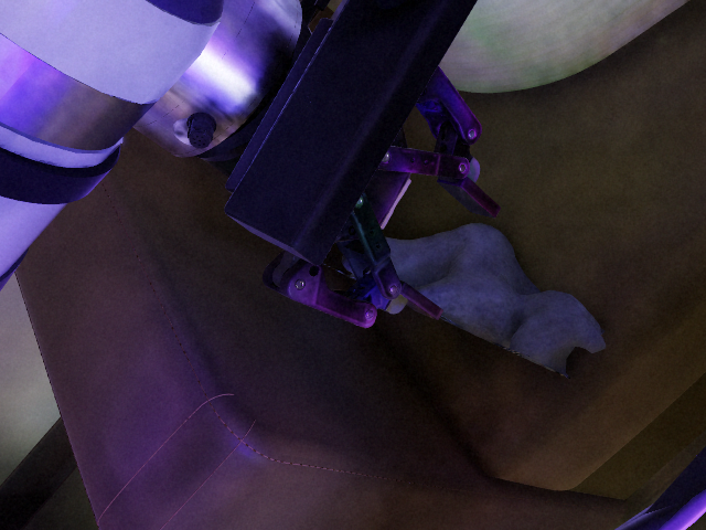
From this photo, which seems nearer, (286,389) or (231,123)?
(231,123)

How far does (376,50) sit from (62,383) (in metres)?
0.26

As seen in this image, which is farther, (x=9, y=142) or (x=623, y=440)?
(x=623, y=440)

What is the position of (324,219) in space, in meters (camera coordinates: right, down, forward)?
(-0.010, -0.016, 0.249)

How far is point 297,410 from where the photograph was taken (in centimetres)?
38.3

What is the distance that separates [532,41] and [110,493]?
368 millimetres

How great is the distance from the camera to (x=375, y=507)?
0.43 meters

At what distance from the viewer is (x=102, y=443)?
0.37 metres

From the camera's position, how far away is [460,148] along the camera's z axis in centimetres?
40.1

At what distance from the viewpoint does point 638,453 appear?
682mm

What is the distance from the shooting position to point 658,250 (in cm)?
48.7

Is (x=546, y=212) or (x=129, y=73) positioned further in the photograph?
(x=546, y=212)

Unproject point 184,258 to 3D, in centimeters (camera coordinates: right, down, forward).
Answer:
(-9.6, -0.3, 42.4)

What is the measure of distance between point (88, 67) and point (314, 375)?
0.931 feet

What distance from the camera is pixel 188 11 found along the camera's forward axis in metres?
0.18

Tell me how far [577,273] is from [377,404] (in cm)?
16.8

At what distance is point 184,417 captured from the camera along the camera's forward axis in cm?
34.5

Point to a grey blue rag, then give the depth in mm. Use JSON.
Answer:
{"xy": [515, 321], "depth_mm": 478}
